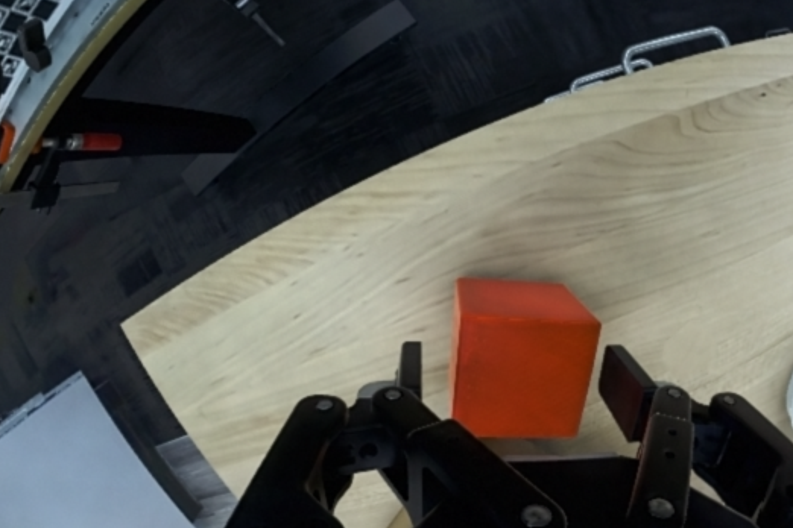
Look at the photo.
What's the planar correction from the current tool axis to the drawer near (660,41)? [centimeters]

Right 13.8 cm / up 18.1 cm

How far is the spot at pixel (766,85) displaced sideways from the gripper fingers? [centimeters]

Right 14.3 cm

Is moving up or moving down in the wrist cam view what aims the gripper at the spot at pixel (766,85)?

Up

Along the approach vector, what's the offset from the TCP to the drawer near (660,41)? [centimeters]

15.2 cm

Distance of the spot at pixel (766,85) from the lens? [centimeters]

15.6 cm

